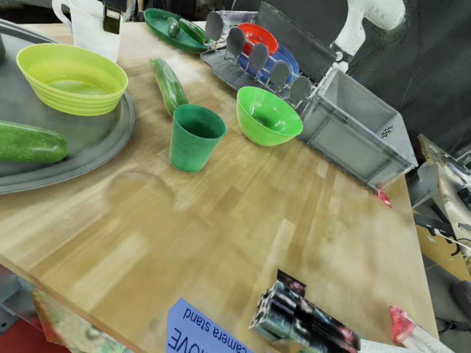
- straight-line distance the green zucchini located at column 29, row 140 to the small green pepper located at column 172, row 29: 0.506 meters
- the dark green cup located at column 190, row 139 width (real): 0.068 meters
- estimated width of the green bowl located at column 278, row 129: 0.134 meters
